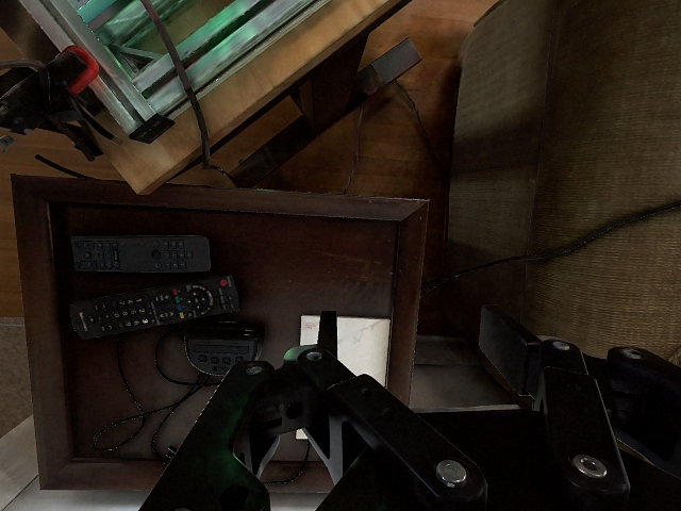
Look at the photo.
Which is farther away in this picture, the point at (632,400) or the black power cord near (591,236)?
black power cord near (591,236)
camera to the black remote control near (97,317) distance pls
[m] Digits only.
0.447
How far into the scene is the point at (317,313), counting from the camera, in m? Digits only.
0.488
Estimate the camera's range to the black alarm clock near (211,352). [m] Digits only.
0.446
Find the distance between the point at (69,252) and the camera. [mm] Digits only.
457
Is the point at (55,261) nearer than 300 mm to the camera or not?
No.
